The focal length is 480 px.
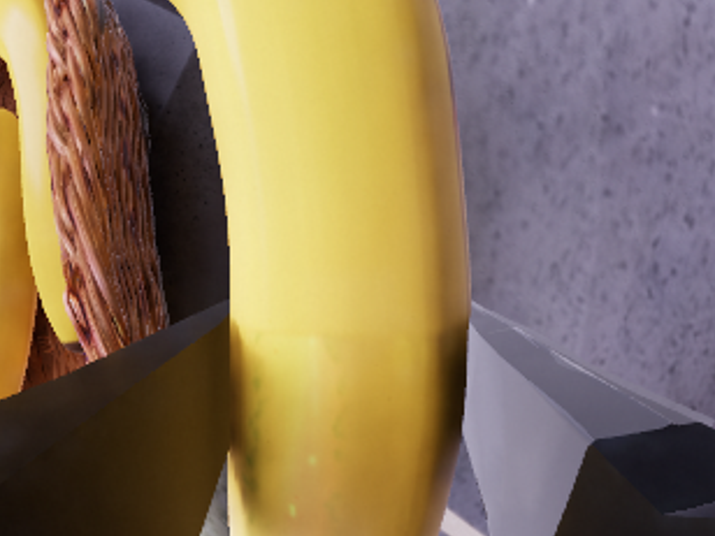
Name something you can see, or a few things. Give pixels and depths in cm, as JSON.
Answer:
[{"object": "yellow banana", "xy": [356, 451], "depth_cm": 5.9}]

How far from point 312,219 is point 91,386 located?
3.2 cm

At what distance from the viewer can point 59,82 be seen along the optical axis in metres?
0.110

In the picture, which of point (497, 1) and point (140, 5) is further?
point (140, 5)

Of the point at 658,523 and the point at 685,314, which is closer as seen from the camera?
the point at 658,523

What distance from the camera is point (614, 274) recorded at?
15.9 cm

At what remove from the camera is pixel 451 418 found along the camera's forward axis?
64 mm

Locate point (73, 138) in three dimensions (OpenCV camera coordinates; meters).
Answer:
(-0.079, -0.036, 0.114)

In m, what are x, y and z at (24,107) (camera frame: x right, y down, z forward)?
(-0.138, -0.065, 0.157)

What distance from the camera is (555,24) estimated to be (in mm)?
156

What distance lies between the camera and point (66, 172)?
0.112 m

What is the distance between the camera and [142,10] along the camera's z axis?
192mm

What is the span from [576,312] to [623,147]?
0.064m

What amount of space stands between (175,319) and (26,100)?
11.5 cm

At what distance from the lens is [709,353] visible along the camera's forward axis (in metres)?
0.152

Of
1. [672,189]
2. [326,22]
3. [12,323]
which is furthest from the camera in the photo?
[12,323]

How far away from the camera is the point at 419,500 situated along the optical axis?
0.060 metres

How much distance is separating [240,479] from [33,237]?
153 millimetres
